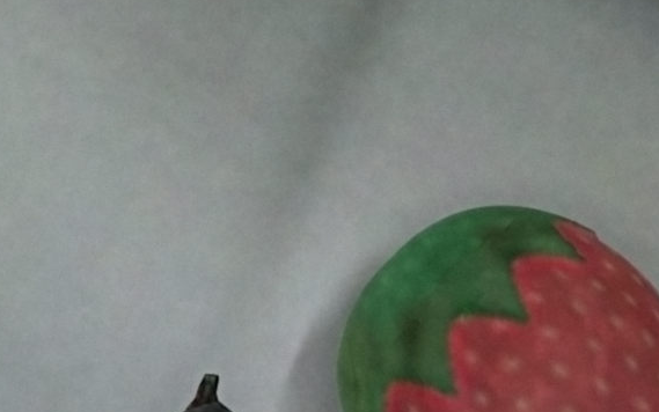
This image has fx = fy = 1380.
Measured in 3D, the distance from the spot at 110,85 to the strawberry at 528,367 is 0.10 metres.
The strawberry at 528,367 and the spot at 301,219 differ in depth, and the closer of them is the strawberry at 528,367.
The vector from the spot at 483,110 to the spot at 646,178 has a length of 0.03 metres.
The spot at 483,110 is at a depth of 0.24 metres.
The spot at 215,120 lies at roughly 0.24 metres from the camera.
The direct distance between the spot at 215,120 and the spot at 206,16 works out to 0.02 metres.
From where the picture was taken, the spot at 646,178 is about 0.24 metres away.
